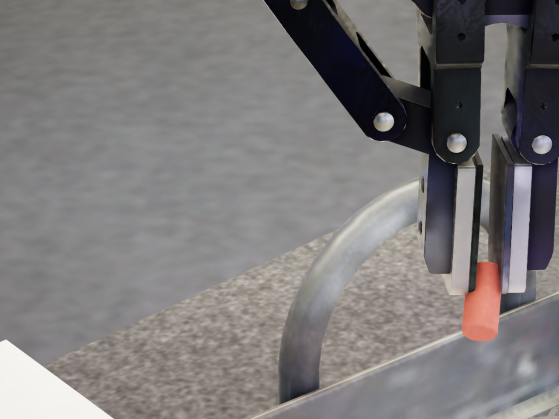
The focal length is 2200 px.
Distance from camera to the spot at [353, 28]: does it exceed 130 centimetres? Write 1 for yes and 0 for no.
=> 0
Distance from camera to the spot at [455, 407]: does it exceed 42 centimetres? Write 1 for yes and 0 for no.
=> 1
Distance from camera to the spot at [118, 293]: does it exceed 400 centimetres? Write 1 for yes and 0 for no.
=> 0
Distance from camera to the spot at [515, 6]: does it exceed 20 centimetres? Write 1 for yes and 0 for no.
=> 1
